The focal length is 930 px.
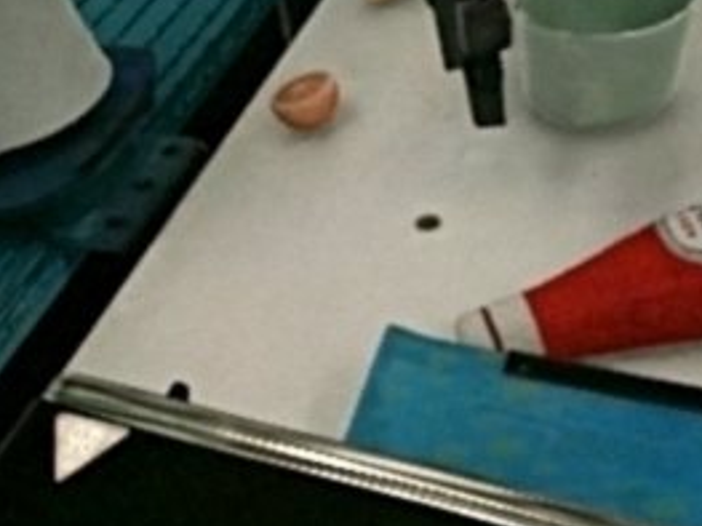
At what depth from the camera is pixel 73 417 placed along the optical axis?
330 millimetres

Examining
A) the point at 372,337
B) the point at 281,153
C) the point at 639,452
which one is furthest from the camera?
the point at 281,153

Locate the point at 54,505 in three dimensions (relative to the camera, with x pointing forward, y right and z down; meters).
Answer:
(0.304, -0.102, 0.083)

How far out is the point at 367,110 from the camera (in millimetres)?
793

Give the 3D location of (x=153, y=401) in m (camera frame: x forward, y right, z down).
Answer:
(0.332, -0.073, 0.051)

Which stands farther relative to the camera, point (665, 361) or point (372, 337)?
point (372, 337)

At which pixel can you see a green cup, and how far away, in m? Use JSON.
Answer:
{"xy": [631, 52], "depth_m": 0.666}

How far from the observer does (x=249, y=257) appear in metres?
0.679

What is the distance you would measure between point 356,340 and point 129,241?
208mm

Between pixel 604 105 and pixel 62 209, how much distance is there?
414 millimetres

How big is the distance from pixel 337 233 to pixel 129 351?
174 millimetres

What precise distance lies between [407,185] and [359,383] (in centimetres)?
19.2

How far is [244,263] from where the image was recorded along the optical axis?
26.61 inches

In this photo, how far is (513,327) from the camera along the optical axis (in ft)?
1.790

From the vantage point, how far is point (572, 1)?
2.525 feet

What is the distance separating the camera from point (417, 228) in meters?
0.675

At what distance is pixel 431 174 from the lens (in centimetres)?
71.7
